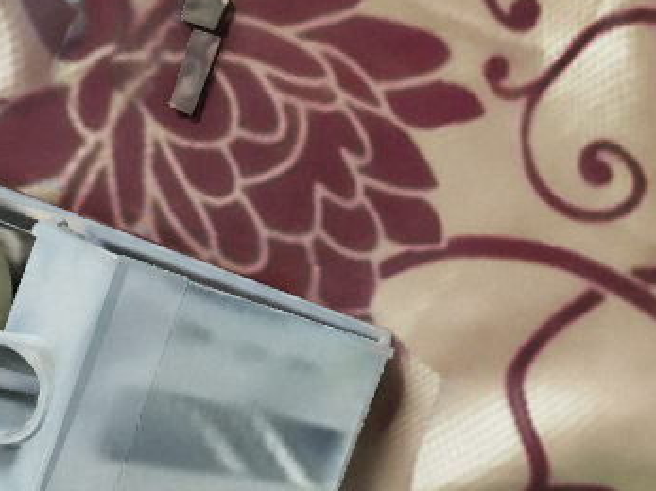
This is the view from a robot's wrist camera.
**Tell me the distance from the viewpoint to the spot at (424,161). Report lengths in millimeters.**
202

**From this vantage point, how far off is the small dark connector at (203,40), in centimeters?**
20.8

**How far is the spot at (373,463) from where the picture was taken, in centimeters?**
18.8

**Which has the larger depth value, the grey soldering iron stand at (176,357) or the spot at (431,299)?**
spot at (431,299)

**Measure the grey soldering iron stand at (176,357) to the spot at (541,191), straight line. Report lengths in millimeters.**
134

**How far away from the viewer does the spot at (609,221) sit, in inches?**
7.5

